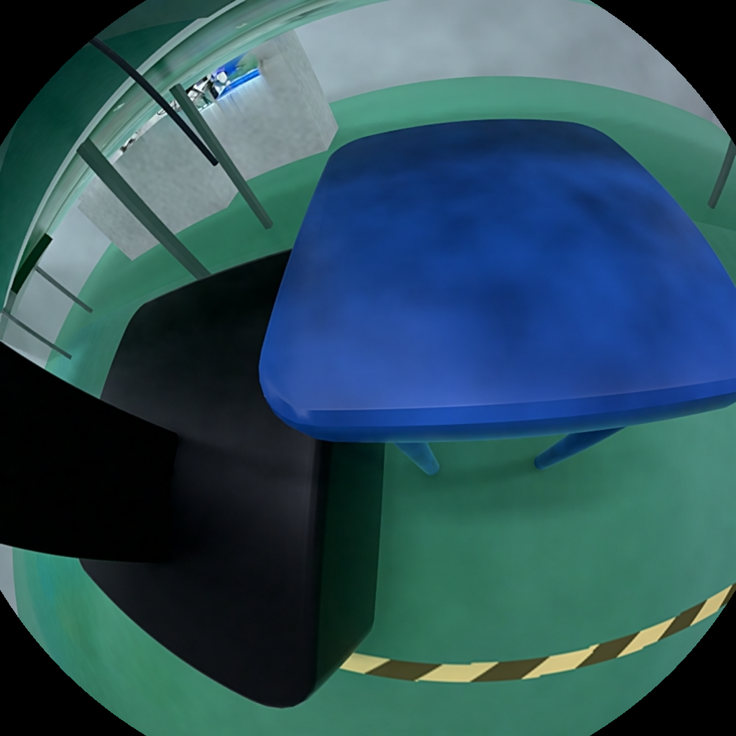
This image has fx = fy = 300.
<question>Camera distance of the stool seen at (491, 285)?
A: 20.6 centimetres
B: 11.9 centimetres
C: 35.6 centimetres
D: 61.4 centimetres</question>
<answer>B</answer>
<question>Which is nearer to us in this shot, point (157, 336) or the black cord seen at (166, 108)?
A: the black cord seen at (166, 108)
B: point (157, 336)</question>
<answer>A</answer>
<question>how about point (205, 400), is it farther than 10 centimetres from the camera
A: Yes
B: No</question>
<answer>A</answer>
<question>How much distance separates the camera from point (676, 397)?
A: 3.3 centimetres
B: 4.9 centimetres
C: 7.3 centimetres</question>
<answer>C</answer>
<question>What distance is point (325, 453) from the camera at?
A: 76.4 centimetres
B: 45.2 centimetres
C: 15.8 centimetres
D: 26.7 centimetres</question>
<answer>D</answer>
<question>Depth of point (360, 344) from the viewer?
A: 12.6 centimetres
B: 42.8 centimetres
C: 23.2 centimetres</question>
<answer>A</answer>
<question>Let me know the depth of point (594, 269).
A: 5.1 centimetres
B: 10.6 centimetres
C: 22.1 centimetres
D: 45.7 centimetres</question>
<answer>B</answer>
